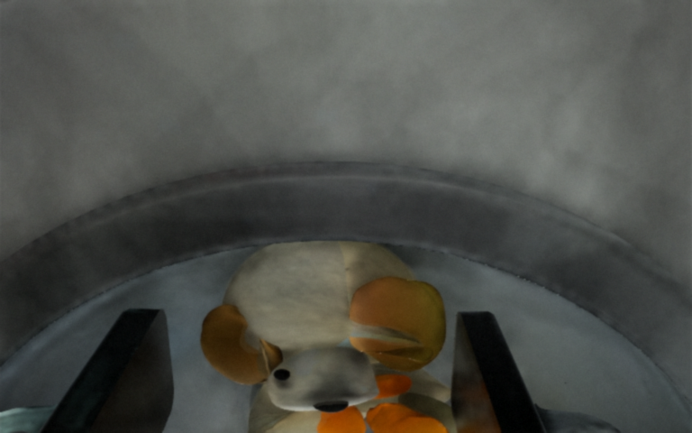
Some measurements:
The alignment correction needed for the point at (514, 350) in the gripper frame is 4.7 cm to the right and 1.6 cm down.
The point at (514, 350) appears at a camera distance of 14.9 cm.
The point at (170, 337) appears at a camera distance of 14.8 cm.
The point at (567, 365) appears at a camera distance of 14.0 cm.
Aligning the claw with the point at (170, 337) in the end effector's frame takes 3.5 cm to the left and 1.3 cm down.
